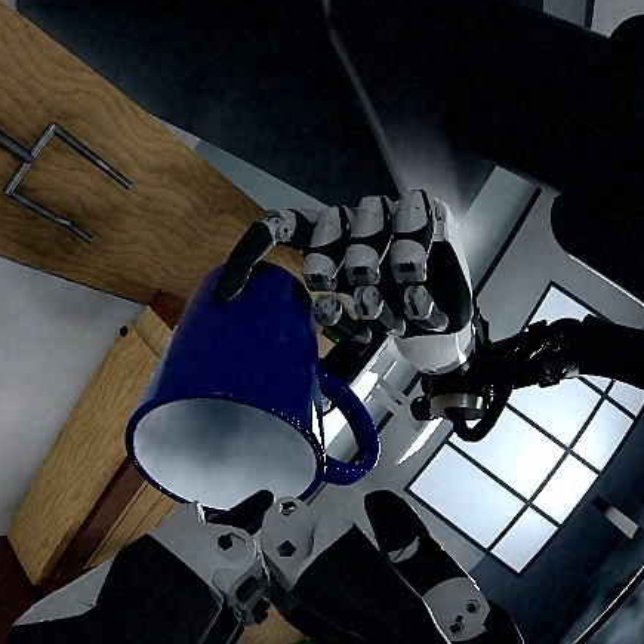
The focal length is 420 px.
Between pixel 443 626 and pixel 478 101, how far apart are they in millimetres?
318

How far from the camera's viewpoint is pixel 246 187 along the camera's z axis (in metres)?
1.278

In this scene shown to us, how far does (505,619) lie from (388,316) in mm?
130

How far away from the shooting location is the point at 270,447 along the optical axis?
0.182 m

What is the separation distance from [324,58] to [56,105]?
133 millimetres

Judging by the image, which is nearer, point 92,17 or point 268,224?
point 268,224

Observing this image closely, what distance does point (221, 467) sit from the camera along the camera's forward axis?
0.174 meters

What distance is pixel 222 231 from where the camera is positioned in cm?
28.0

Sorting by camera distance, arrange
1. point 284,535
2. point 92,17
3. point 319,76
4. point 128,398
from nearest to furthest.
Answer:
point 284,535, point 319,76, point 128,398, point 92,17

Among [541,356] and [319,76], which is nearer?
[319,76]

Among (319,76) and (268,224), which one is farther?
(319,76)

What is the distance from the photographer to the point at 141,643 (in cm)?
3.9

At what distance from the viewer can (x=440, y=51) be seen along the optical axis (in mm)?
246

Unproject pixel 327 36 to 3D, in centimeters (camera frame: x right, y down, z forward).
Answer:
(0.4, -13.7, 17.2)

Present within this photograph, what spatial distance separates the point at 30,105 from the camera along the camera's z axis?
0.440 feet

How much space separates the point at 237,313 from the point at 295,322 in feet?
0.083

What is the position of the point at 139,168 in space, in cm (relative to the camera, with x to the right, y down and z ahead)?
(-9.6, -8.1, 20.0)

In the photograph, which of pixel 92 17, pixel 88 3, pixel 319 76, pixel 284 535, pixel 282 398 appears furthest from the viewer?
pixel 92 17

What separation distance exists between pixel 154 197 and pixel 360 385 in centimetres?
62.8

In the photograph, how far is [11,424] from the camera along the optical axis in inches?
8.61

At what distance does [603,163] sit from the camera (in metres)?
0.202

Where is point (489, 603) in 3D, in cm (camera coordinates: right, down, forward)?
(4.5, 7.5, 9.0)

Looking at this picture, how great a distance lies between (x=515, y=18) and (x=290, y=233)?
0.827 ft
